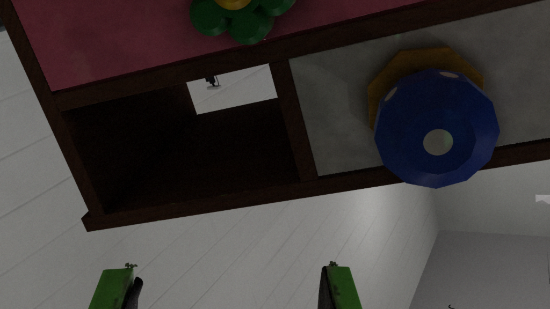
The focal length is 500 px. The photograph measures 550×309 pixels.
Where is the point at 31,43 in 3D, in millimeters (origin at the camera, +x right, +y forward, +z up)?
(-102, 209, 47)

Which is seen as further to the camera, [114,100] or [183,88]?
[183,88]

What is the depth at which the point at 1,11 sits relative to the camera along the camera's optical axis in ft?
0.676

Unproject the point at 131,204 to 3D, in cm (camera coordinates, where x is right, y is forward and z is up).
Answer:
(-7.0, 24.3, -2.4)

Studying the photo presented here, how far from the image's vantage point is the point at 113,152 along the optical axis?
25.6 centimetres

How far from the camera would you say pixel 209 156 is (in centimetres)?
27.8

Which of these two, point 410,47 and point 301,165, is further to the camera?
point 301,165

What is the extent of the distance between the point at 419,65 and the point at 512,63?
33mm

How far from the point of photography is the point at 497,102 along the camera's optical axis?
0.188 meters

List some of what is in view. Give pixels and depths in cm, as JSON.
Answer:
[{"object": "blue knob", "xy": [425, 130], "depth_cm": 15.6}]

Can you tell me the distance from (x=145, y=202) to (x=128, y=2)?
9.5cm

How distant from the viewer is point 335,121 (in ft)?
0.661

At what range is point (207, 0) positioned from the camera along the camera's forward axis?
158 mm

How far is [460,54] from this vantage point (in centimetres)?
18.3

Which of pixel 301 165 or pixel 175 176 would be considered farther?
pixel 175 176

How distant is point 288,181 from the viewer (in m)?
0.219

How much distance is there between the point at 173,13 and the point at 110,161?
0.093m

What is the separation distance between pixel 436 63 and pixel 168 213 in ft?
0.444
